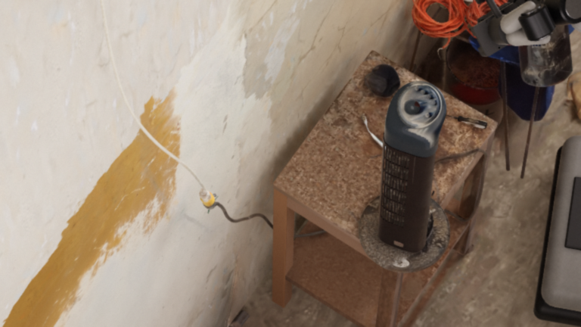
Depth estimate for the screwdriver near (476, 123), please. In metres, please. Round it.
4.8 metres.
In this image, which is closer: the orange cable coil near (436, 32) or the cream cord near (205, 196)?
The cream cord.
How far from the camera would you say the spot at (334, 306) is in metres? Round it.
5.1 metres.
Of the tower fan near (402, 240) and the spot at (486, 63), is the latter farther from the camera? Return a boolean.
True
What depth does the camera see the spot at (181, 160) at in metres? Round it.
4.0 metres.
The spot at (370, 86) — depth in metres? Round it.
4.8 metres.
